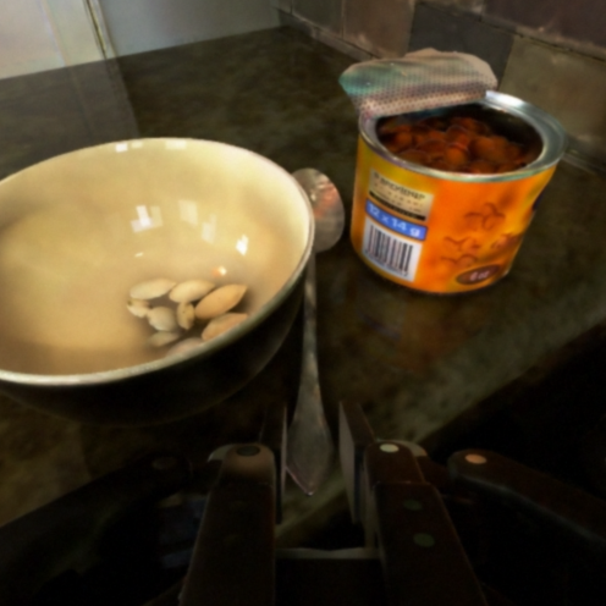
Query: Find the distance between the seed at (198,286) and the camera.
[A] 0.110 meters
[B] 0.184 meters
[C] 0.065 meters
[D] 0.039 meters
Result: B
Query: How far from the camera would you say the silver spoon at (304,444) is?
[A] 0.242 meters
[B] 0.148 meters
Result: B
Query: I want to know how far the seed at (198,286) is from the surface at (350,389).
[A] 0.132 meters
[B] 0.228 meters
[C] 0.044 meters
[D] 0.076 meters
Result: D
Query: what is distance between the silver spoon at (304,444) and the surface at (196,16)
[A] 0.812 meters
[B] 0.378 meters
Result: A
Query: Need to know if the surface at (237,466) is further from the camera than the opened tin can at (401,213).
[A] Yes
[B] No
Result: B
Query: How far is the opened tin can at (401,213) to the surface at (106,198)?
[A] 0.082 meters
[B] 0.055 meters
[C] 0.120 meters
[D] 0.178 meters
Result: C
